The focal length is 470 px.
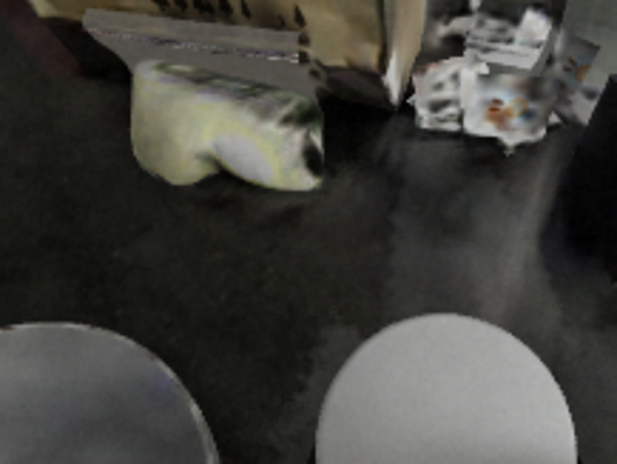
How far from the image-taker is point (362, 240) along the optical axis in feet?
0.994

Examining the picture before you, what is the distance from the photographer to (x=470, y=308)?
0.264 metres

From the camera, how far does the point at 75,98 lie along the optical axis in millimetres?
418

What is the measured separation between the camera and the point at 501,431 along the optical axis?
0.370ft

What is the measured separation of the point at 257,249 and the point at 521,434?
0.730 feet

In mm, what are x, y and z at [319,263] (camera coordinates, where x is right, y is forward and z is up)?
(11, 300, -20)

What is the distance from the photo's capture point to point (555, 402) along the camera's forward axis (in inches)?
4.46

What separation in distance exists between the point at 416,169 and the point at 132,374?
0.208m

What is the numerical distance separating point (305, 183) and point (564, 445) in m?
0.239

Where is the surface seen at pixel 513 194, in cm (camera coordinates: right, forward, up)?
(14.1, 30.0, 2.5)

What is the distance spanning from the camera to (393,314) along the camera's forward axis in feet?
0.893

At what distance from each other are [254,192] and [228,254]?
0.049 metres

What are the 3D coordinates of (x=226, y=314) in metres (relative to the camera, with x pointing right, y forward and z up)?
(-0.043, 0.294, -0.049)

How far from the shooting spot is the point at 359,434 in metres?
0.120

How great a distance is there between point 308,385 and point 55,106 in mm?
300

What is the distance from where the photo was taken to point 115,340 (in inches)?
8.83

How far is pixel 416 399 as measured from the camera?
0.122 meters
